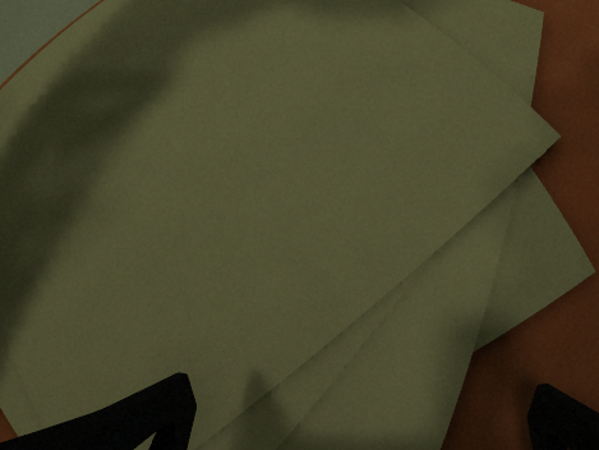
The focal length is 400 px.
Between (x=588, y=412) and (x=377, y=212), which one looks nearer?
(x=588, y=412)

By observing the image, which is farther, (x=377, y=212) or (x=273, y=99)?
(x=273, y=99)

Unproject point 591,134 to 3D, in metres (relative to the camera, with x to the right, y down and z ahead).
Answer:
(0.145, -0.048, 0.162)

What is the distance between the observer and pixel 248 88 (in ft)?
0.63

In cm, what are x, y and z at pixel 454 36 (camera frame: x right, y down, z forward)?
(7.8, -10.2, 18.7)

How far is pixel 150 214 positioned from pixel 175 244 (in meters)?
0.02

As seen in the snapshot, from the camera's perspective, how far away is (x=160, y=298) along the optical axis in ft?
0.54

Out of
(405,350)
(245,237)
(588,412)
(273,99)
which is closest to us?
(588,412)

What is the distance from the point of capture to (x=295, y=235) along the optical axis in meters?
0.16

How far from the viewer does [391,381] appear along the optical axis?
0.459ft

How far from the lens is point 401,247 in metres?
0.15

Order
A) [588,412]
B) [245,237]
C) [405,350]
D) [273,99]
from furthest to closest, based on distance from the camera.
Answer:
1. [273,99]
2. [245,237]
3. [405,350]
4. [588,412]

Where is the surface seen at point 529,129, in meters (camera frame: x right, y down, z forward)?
(0.105, -0.046, 0.162)

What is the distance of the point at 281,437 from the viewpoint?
139 millimetres

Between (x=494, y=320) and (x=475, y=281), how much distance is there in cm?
1.7

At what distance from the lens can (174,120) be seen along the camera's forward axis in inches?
7.58

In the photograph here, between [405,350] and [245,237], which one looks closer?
[405,350]

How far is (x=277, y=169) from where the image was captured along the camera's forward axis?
0.17 m

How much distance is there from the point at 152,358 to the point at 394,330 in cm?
9.9

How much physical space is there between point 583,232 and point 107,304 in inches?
8.51

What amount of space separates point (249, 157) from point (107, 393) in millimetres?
122

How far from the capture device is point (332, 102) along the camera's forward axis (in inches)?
7.12

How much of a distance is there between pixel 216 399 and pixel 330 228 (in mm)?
82
